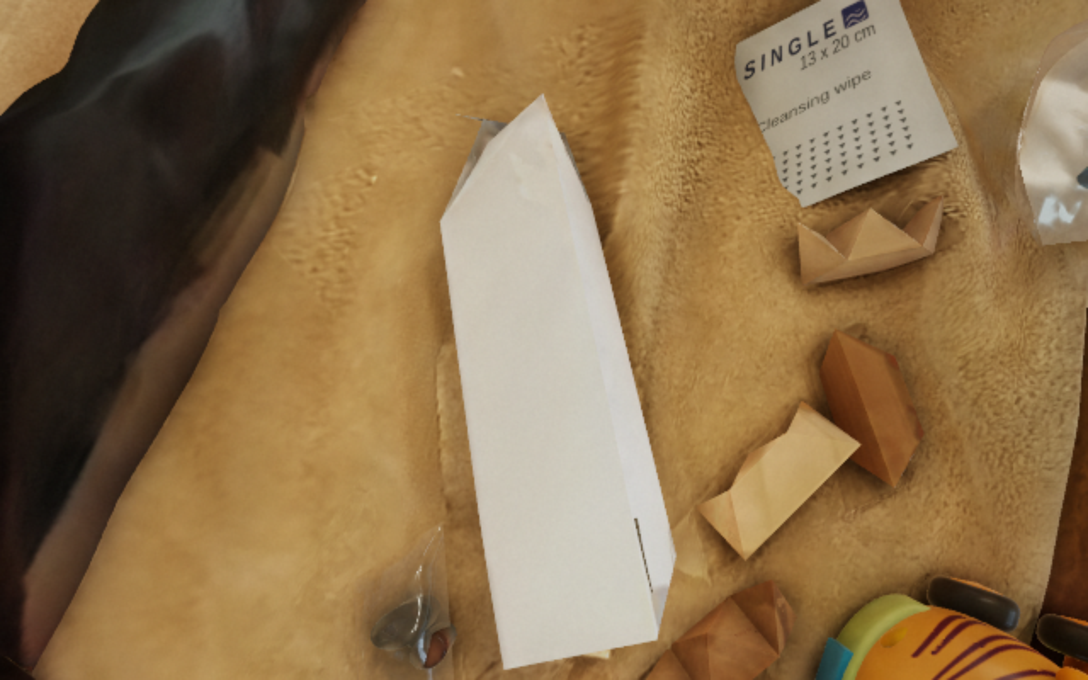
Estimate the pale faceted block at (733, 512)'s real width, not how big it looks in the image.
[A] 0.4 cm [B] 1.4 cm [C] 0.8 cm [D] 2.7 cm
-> D
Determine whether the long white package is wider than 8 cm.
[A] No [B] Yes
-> A
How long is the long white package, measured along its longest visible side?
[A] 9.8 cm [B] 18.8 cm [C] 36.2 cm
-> B
